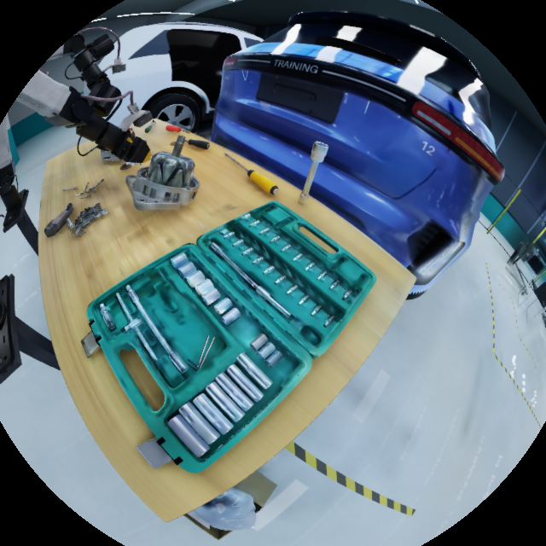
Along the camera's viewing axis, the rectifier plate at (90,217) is 32.4cm out.
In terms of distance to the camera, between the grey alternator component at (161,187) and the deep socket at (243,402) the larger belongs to the grey alternator component.
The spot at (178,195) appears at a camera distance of 34.5cm.
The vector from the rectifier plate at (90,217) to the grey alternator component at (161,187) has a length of 19.7cm.
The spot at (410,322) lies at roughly 124.3cm from the camera.
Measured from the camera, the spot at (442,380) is 100.3cm away.
